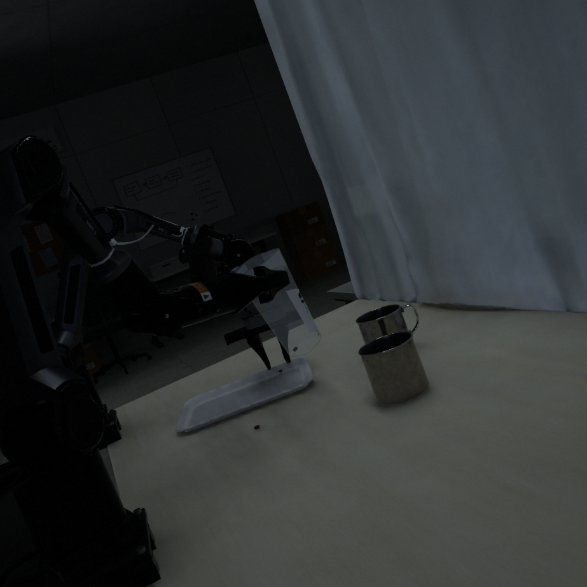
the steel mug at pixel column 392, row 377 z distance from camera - 86.8 centimetres
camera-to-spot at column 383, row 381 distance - 87.5 centimetres
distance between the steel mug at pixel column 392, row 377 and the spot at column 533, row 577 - 42.1 centimetres
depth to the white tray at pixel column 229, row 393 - 123.2 centimetres
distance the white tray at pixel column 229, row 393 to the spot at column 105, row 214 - 41.1 centimetres
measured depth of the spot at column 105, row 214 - 115.0 centimetres
